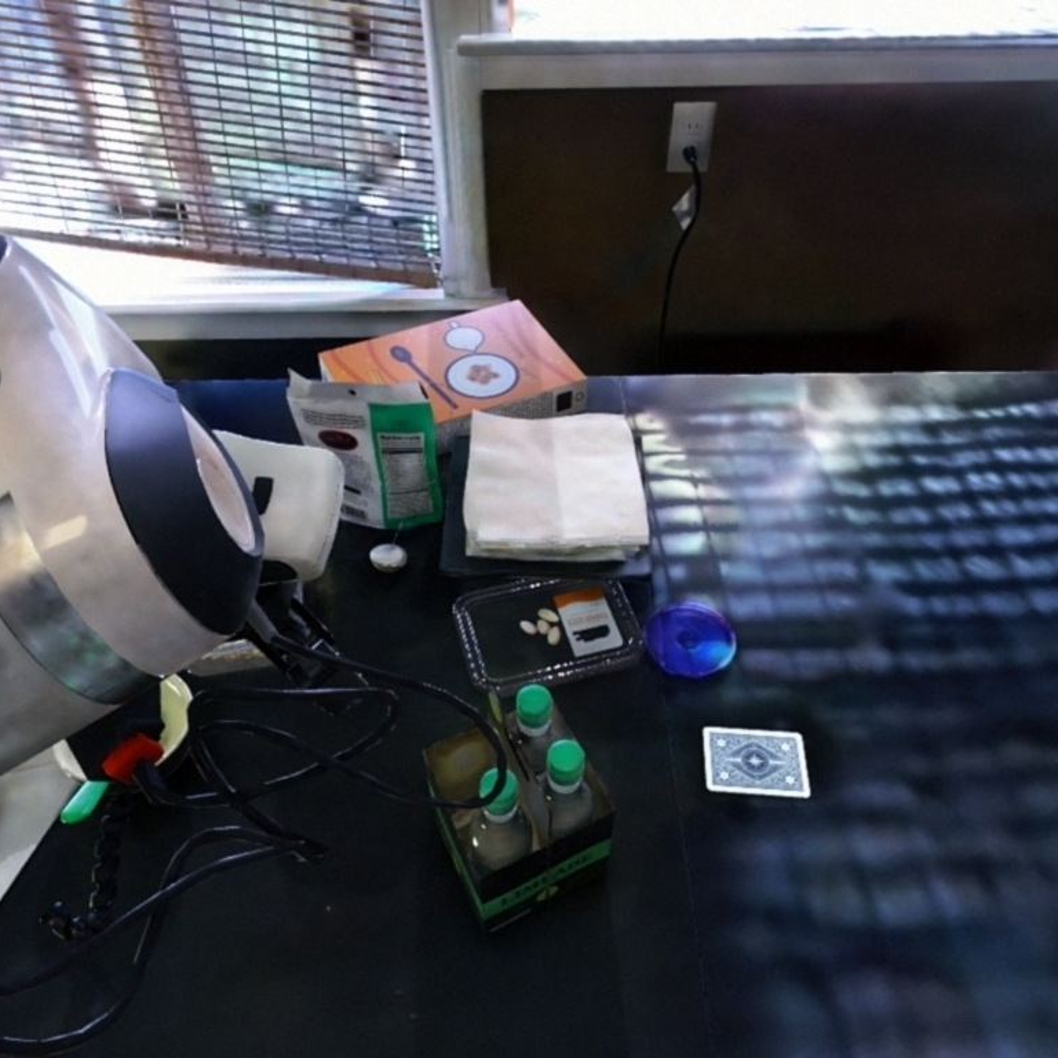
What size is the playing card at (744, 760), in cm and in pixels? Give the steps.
Physical size ≈ 8.8 cm
Opposite edges: (705, 758), (805, 765)
Size in the image = sqrt((805 - 705)^2 + (765 - 758)^2) = 100 px
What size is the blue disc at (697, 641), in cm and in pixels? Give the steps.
Physical size ≈ 8.9 cm
Opposite edges: (645, 641), (735, 641)
Size in the image = 735 - 645 = 90 px
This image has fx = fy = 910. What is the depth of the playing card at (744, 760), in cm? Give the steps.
Depth = focal length * physical size / size in the image = 910 * 8.8 / 100 = 80.1 cm
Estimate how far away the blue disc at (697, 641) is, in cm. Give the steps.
Depth = focal length * physical size / size in the image = 910 * 8.9 / 90 = 90.0 cm
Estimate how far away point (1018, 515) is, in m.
1.024
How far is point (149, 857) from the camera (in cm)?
75.3
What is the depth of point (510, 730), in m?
0.646
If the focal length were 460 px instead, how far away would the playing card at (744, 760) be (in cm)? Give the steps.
Depth = focal length * physical size / size in the image = 460 * 8.8 / 100 = 40.5 cm
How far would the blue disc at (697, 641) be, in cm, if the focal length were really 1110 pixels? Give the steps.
Depth = focal length * physical size / size in the image = 1110 * 8.9 / 90 = 109.8 cm
